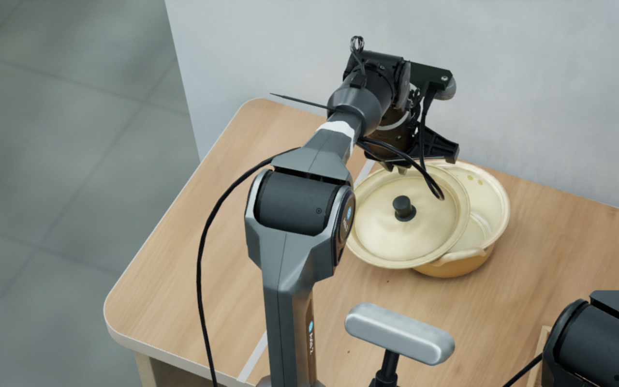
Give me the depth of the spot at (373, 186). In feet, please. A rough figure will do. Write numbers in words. six feet
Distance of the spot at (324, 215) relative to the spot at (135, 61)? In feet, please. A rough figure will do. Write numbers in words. six feet
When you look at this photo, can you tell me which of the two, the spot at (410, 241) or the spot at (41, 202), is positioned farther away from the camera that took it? the spot at (41, 202)
